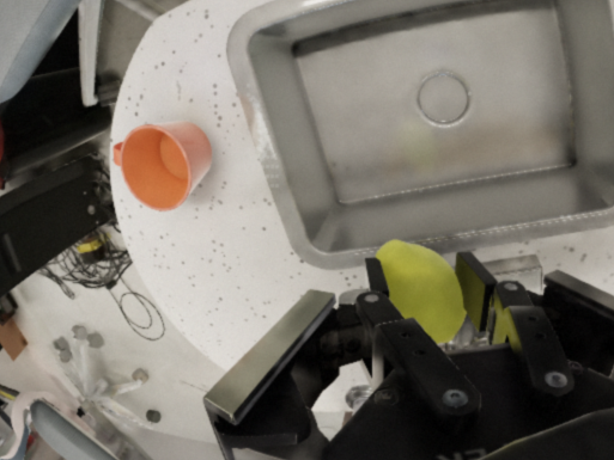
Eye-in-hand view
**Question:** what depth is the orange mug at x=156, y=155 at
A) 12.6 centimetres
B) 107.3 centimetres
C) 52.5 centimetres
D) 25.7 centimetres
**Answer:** D)

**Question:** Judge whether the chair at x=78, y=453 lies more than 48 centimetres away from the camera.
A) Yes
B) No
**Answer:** A)

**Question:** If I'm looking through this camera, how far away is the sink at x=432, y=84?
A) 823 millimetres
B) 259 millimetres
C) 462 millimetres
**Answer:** B)

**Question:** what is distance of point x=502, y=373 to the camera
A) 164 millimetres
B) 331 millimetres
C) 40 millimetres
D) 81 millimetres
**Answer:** D)

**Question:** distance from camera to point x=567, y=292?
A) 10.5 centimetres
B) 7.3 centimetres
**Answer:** A)

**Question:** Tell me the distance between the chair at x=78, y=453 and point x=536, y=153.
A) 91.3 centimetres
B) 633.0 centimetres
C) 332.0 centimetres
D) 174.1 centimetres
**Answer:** D)

